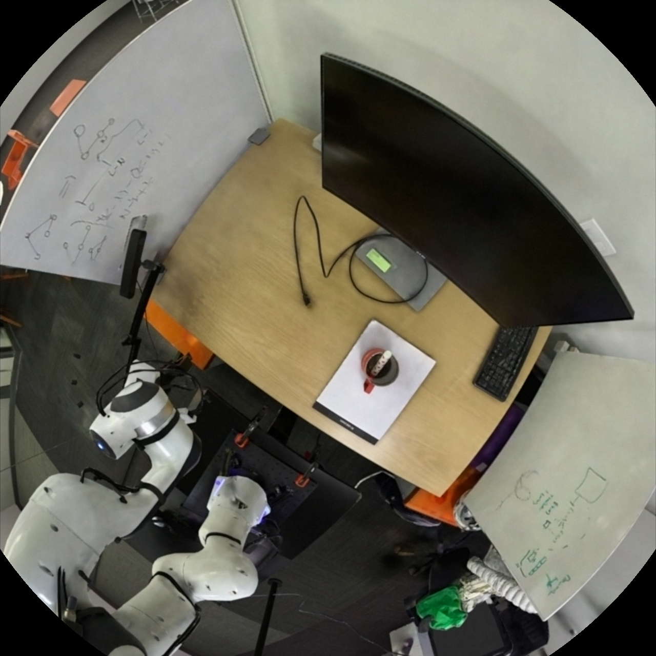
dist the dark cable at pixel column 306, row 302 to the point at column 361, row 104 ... 50.4 centimeters
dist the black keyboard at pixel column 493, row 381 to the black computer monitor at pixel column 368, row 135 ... 71.6 centimeters
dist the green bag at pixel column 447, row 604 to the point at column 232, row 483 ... 150.0 centimeters
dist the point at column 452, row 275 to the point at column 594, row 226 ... 40.7 centimeters
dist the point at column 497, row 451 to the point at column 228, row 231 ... 132.6 centimeters
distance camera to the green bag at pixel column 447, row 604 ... 86.5 centimeters
